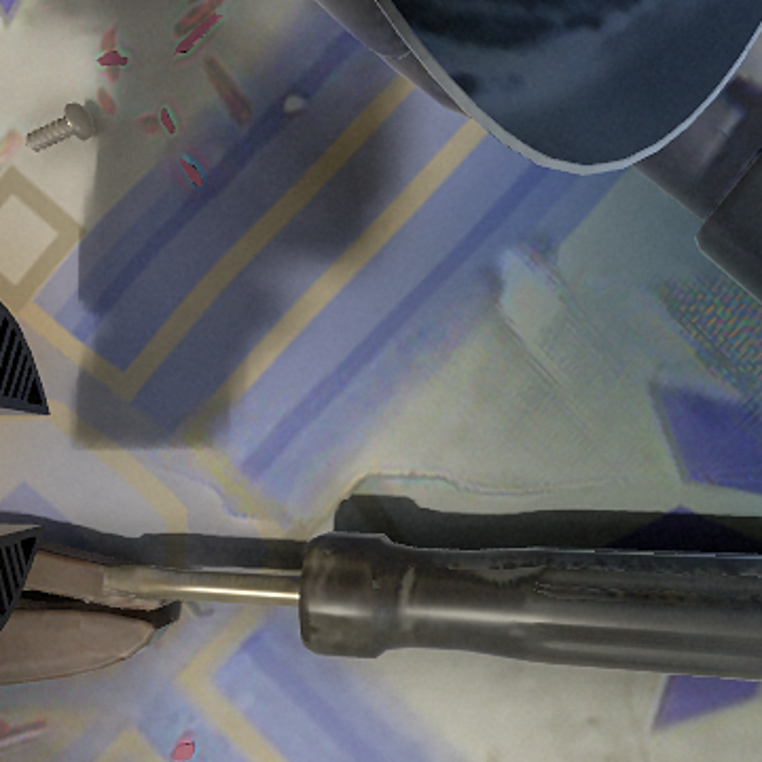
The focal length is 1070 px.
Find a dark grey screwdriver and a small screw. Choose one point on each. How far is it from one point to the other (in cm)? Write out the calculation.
Dark grey screwdriver: pixel (521, 595), depth ~ 19.2 cm
Small screw: pixel (79, 123), depth ~ 22.7 cm
Difference in the image plane ~ 12.9 cm
Depth difference = 22.7 - 19.2 = 3.5 cm
Straight-line distance = sqrt(difference in the image plane**2 + depth difference**2) = sqrt(12.9**2 + 3.5**2) = 13.4 cm
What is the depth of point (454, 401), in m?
0.219
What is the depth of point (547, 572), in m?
0.194
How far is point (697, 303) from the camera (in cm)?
21.3
